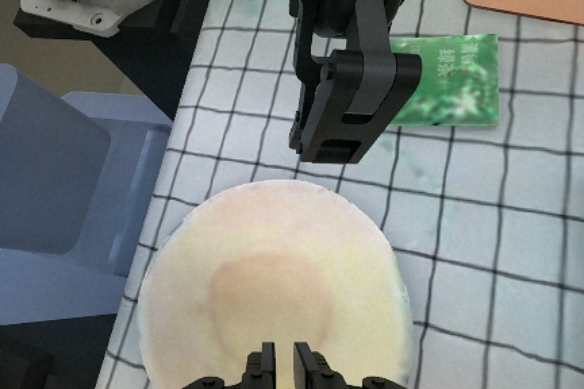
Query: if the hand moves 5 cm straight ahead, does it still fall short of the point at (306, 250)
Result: Yes.
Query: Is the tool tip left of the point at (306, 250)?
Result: Yes.
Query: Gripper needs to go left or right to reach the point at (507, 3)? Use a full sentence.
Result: For alignment with the point at (507, 3), the direction of travel is right.
